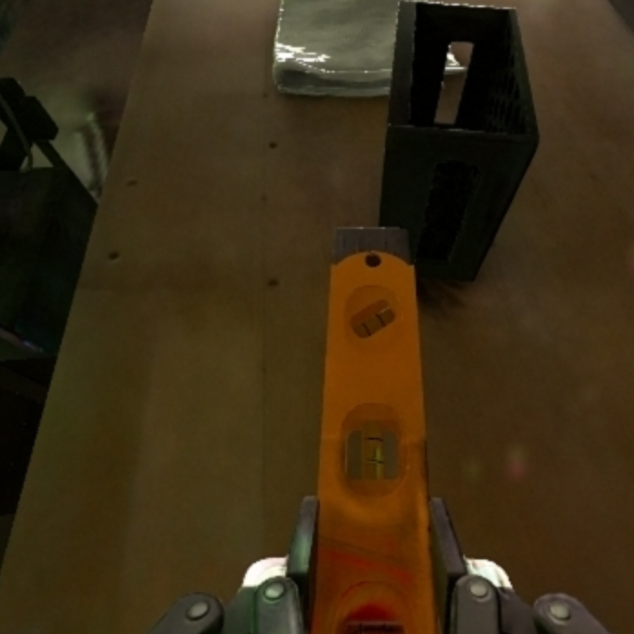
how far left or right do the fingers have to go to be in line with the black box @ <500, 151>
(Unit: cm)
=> Approximately 6.7 cm to the right.
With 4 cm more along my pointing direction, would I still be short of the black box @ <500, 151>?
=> yes
